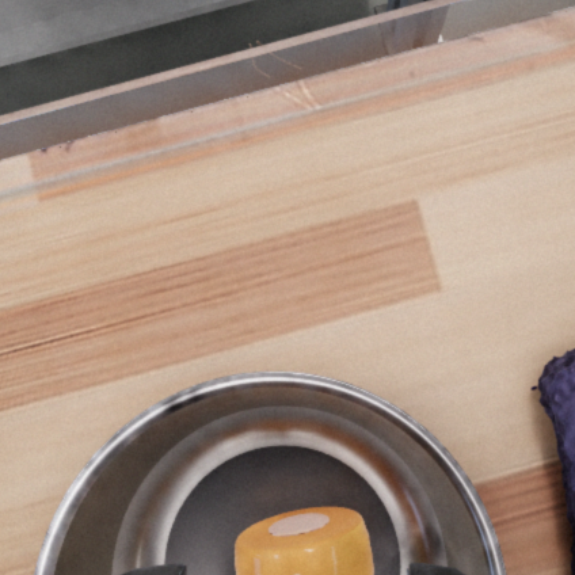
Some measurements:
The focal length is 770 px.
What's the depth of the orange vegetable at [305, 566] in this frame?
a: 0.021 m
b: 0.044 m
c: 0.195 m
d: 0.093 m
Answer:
c: 0.195 m
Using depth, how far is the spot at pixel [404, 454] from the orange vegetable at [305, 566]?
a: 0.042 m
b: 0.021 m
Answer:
a: 0.042 m
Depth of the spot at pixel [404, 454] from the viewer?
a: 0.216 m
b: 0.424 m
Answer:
a: 0.216 m
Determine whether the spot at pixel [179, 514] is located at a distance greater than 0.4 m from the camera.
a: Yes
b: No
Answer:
b: No
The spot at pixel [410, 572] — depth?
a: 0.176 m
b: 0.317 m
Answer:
a: 0.176 m
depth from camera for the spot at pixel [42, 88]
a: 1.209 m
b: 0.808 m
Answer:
b: 0.808 m
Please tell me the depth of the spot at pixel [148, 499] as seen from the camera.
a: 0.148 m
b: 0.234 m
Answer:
b: 0.234 m
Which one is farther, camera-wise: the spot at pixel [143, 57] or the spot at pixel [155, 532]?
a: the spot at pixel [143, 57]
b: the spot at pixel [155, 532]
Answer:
a: the spot at pixel [143, 57]
